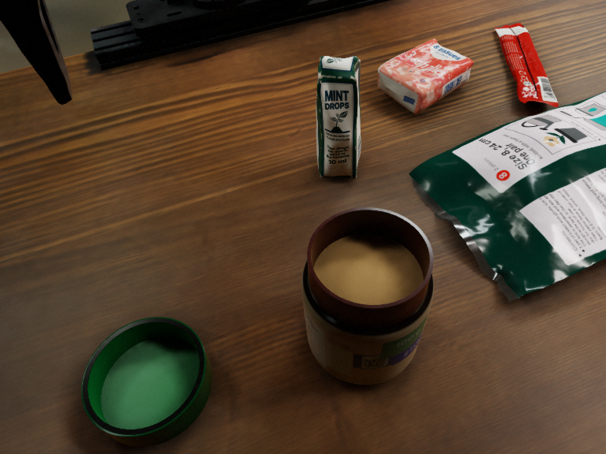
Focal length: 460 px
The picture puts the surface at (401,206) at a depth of 349 millimeters.
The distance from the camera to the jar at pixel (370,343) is 217 millimeters.
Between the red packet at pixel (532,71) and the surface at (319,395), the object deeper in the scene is the red packet at pixel (532,71).
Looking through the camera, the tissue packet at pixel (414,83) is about 402 millimeters away.
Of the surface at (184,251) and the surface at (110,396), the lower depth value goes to the surface at (110,396).
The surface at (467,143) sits 369 millimeters from the camera.
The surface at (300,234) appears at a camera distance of 336 millimeters.
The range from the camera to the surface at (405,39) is 504 millimeters.
